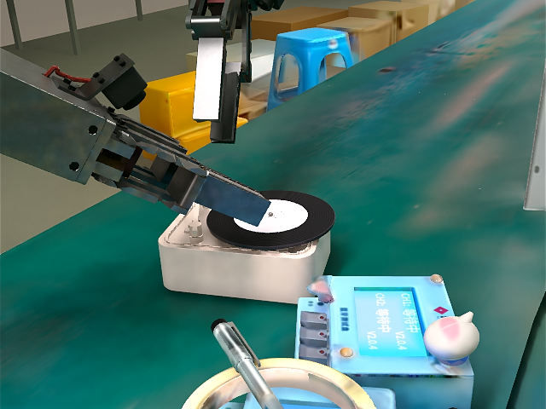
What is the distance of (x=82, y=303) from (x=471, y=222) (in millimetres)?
357

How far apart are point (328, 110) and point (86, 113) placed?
64.4 centimetres

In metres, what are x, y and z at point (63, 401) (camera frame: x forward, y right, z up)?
(0.398, -0.132, -0.124)

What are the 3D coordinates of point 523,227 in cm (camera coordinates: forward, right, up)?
(58.0, 22.9, -2.1)

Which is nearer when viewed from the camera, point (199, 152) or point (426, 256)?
point (426, 256)

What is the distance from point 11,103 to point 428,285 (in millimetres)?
274

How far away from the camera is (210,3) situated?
522 mm

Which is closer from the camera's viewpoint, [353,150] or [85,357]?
[85,357]

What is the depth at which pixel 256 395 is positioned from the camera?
300mm

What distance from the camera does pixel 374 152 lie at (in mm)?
782

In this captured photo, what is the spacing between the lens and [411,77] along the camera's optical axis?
1.11 metres

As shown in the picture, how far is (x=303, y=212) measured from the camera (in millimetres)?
518

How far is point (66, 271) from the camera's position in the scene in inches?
21.46

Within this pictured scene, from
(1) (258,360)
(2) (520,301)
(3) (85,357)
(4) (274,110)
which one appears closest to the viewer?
(1) (258,360)

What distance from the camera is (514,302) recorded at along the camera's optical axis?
1.569 feet

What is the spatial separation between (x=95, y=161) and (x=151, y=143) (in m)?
0.04

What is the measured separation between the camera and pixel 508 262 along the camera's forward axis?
532 mm

